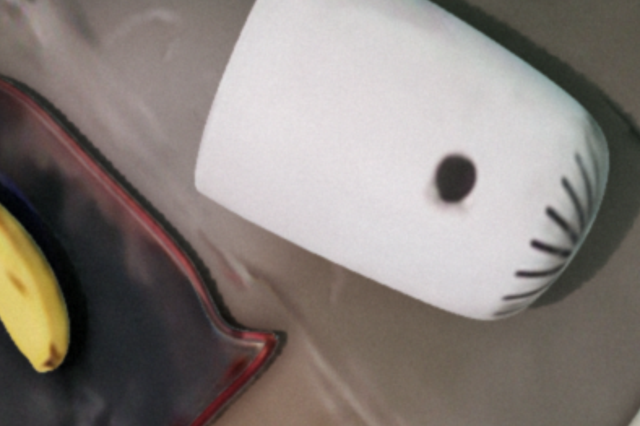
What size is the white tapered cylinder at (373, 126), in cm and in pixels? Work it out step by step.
Real size ≈ 14.3 cm
Opposite edges: (232, 55), (587, 233)
Size in pixels = √((587 − 232)² + (233 − 55)²) = 397 px
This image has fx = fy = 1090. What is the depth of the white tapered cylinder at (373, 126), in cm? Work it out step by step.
Distance from the camera = focal length × real size ÷ size in pixels = 1090 × 14.3 ÷ 397 = 39.3 cm
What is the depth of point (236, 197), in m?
0.41
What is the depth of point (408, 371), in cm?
46.5
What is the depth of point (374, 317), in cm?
47.2
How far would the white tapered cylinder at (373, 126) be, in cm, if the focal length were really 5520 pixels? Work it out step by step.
Distance from the camera = focal length × real size ÷ size in pixels = 5520 × 14.3 ÷ 397 = 198.8 cm
